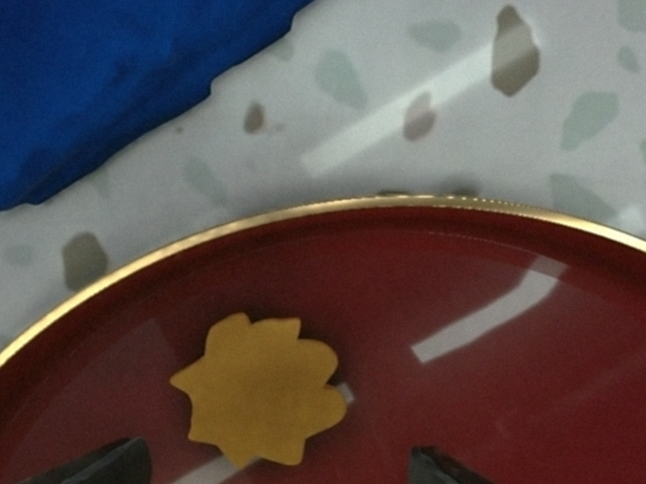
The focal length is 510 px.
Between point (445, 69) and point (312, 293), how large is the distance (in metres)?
0.075

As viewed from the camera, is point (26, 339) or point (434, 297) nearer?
point (26, 339)

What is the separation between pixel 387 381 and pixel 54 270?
10.5cm

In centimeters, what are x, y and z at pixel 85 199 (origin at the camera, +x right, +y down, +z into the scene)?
(-7.1, -1.3, 15.0)

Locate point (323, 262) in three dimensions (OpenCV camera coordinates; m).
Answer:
(0.000, 0.006, 0.148)

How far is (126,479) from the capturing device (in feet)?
0.325

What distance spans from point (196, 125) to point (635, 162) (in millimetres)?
129

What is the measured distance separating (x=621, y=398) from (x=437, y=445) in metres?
0.056

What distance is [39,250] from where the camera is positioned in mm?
151

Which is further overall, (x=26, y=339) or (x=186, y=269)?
(x=186, y=269)

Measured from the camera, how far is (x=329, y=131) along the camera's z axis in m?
0.150

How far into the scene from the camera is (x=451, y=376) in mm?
153

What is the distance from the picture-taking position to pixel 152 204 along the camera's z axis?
151 millimetres

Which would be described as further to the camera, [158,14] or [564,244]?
[564,244]

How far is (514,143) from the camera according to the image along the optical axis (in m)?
0.152

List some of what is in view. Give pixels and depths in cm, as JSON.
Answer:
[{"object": "golden flower cookie", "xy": [231, 386], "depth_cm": 13.7}]

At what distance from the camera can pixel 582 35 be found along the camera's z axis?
14.9 centimetres

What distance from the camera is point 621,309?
15.2 centimetres
